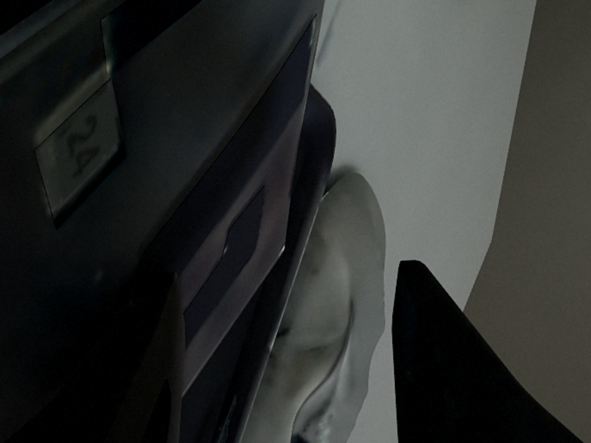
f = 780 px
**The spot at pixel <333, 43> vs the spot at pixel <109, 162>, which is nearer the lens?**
the spot at pixel <109, 162>

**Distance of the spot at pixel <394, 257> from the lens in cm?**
roughly 32.4 cm

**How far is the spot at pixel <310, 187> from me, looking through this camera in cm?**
roughly 18.5 cm

